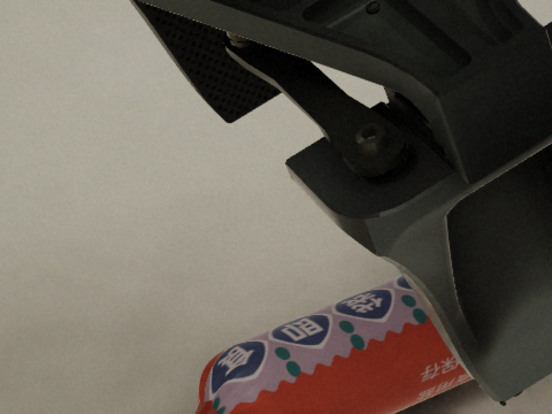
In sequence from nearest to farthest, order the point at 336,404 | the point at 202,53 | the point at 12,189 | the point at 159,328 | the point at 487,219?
the point at 487,219
the point at 202,53
the point at 336,404
the point at 159,328
the point at 12,189

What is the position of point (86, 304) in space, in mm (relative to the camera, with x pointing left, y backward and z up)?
(45, -646, -23)

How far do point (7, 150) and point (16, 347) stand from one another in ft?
0.29

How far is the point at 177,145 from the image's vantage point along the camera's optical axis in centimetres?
70.6

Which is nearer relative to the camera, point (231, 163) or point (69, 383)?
point (69, 383)

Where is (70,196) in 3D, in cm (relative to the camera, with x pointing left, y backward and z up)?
(5.2, -68.6, 0.3)

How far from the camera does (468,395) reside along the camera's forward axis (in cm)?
61.5

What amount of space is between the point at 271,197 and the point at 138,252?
0.04 meters

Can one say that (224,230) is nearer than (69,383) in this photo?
No

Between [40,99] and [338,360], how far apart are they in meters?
0.17

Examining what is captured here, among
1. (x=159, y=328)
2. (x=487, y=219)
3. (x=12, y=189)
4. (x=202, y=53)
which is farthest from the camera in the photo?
(x=12, y=189)

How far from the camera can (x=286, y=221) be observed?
0.68 m

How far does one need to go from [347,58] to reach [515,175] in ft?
0.15

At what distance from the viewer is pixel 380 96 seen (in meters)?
0.73

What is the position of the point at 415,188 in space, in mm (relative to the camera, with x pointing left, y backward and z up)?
(-22, -421, 3)

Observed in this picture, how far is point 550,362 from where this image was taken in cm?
48.1

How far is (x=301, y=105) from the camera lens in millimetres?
436

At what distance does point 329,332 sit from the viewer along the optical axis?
58.8 cm

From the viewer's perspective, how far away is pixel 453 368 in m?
0.60

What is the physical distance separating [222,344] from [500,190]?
7.48 inches

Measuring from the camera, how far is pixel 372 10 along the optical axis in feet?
1.41

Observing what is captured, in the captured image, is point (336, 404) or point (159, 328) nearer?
point (336, 404)

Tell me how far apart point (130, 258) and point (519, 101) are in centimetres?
26.4
